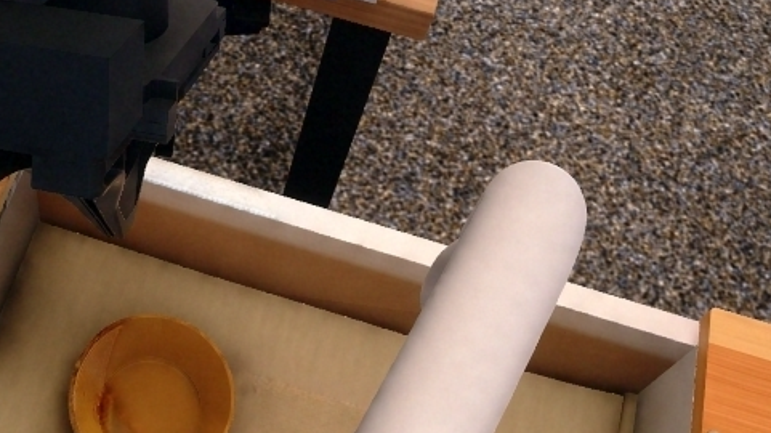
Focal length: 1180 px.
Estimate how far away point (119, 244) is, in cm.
62.1
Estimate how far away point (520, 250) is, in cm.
26.0
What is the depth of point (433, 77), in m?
1.232
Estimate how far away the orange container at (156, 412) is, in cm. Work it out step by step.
Physical size ≈ 7.9 cm
Edges: (69, 398), (235, 398)
Apparent size = 235 - 69 = 166 px
Distance = focal length * physical size / apparent size = 1180 * 7.9 / 166 = 56.2 cm
